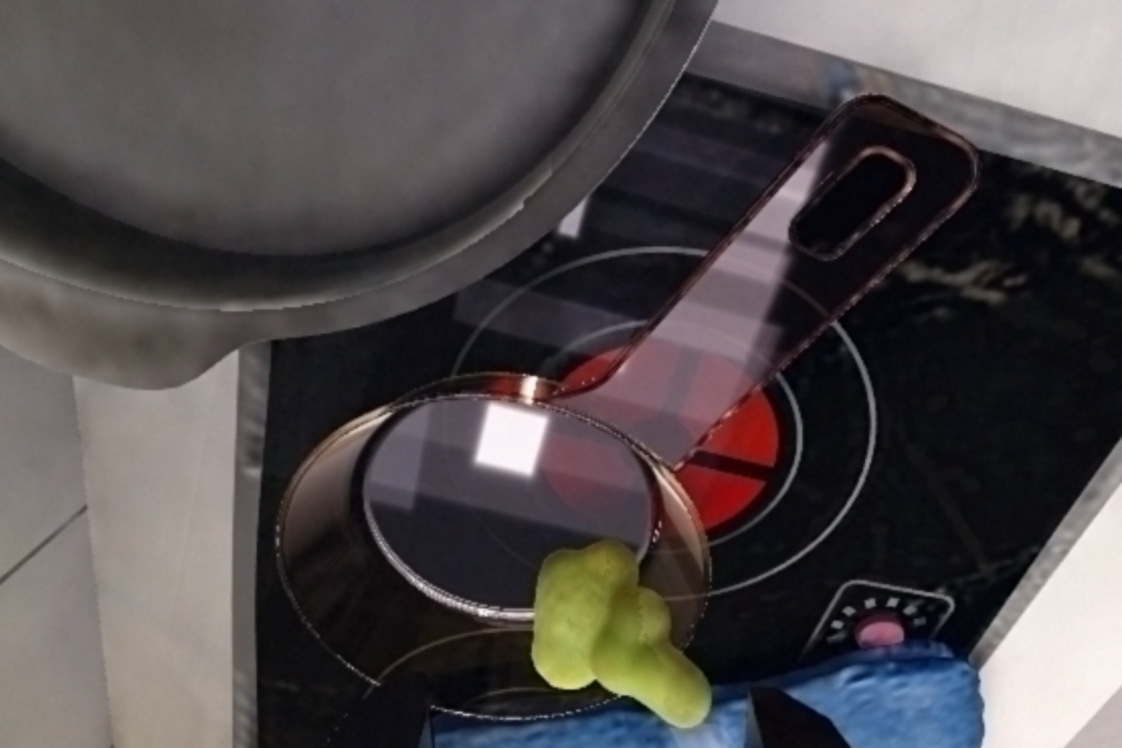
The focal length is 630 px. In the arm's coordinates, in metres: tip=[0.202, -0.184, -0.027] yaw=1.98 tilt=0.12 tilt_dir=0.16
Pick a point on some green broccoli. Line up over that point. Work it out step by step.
Green broccoli: at (581, 611)
Where the gripper would land: (597, 494)
Offset right in the picture: about -0.003 m
Offset up in the picture: about -0.015 m
Picture right, in the arm's axes = (cos(yaw), sin(yaw)) = (cos(1.98), sin(1.98)) = (-0.398, 0.917)
Picture up, in the arm's axes = (-sin(yaw), cos(yaw)) = (-0.917, -0.398)
Move = offset right * picture right + offset up * picture up = -0.003 * (-0.398, 0.917) + (-0.015) * (-0.917, -0.398) = (0.015, 0.003) m
New position = tip + move = (0.202, -0.184) + (0.015, 0.003) = (0.217, -0.181) m
Distance to move = sqrt(0.015^2 + 0.003^2) = 0.015 m
Lined up before the move (within 0.02 m)? 0.015 < 0.02, so yes
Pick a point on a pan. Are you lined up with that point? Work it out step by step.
Pan: at (368, 569)
Where the gripper would land: (597, 494)
Offset right in the picture: about -0.054 m
Offset up in the picture: about -0.020 m
Picture right, in the arm's axes = (cos(yaw), sin(yaw)) = (cos(1.98), sin(1.98)) = (-0.398, 0.917)
Picture up, in the arm's axes = (-sin(yaw), cos(yaw)) = (-0.917, -0.398)
Move = offset right * picture right + offset up * picture up = -0.054 * (-0.398, 0.917) + (-0.020) * (-0.917, -0.398) = (0.040, -0.042) m
New position = tip + move = (0.202, -0.184) + (0.040, -0.042) = (0.242, -0.226) m
Distance to move = sqrt(0.040^2 + (-0.042)^2) = 0.058 m
Lined up (within 0.02 m)? 0.058 >= 0.02, so no
